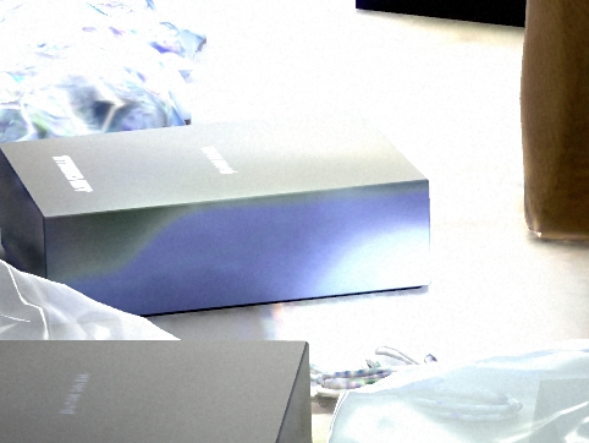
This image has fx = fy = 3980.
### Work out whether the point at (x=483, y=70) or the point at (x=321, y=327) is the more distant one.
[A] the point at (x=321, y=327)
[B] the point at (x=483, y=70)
[B] the point at (x=483, y=70)

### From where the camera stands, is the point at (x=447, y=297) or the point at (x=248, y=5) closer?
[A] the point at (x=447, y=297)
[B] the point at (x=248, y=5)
[A] the point at (x=447, y=297)

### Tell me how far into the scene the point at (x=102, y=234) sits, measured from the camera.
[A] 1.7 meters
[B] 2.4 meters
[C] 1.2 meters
[A] 1.7 meters

